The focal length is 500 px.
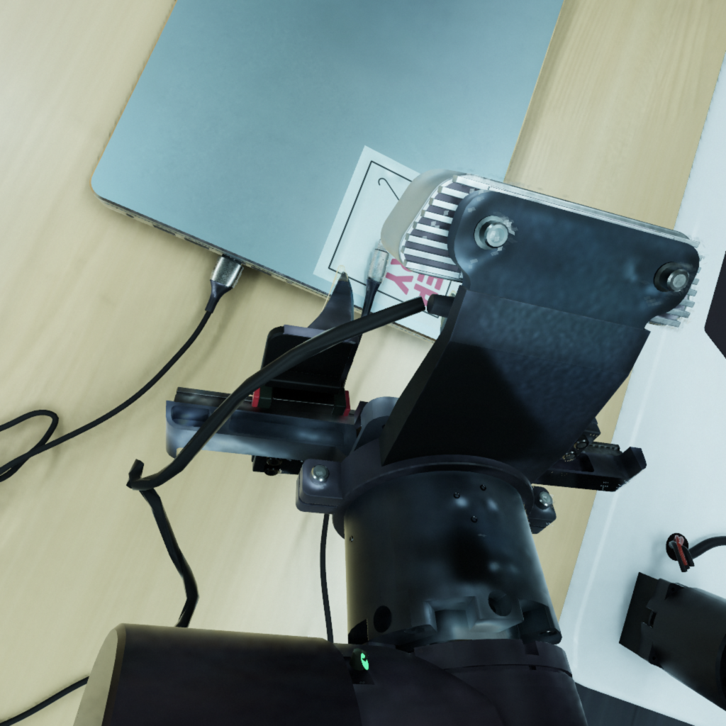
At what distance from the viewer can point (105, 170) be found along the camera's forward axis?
0.28 metres

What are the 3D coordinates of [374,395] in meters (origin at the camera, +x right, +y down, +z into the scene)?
(0.008, 0.021, 0.327)

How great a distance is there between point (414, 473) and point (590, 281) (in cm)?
6.8

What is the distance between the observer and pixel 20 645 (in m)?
0.27

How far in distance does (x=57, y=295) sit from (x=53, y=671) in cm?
20.5

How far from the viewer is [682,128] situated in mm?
406

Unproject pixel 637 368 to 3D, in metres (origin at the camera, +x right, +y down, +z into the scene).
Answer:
(0.210, 0.004, 0.388)

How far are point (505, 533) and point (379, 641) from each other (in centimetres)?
4.2

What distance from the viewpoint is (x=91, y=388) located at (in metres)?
0.29

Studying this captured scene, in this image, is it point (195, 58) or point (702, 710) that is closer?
point (195, 58)

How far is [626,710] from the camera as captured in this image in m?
1.18

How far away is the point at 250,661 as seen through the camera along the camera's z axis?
0.09 meters

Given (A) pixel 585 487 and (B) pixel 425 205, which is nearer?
(B) pixel 425 205

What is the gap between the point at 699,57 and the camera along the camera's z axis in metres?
0.42

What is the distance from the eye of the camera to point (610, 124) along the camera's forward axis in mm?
390

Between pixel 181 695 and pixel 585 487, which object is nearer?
pixel 181 695

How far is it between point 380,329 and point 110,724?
275 mm
